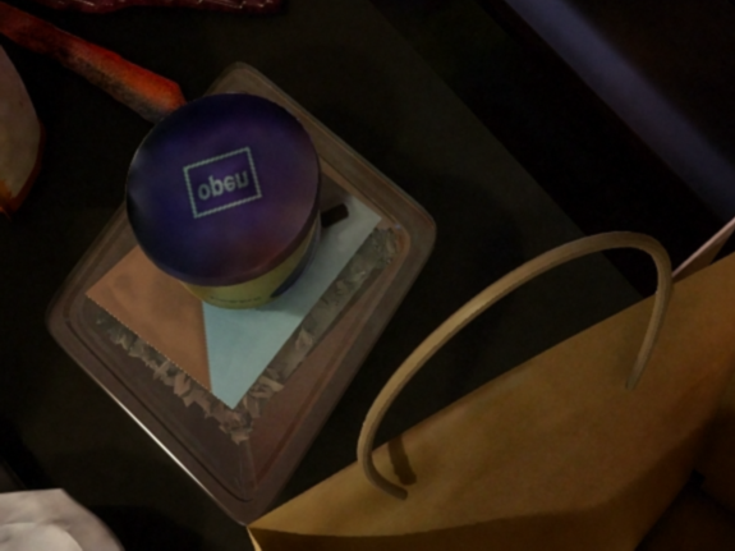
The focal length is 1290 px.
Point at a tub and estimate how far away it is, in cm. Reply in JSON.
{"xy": [208, 225], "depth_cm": 59.4}
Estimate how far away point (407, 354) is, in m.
0.695
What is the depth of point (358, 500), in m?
0.404
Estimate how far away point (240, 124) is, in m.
0.617
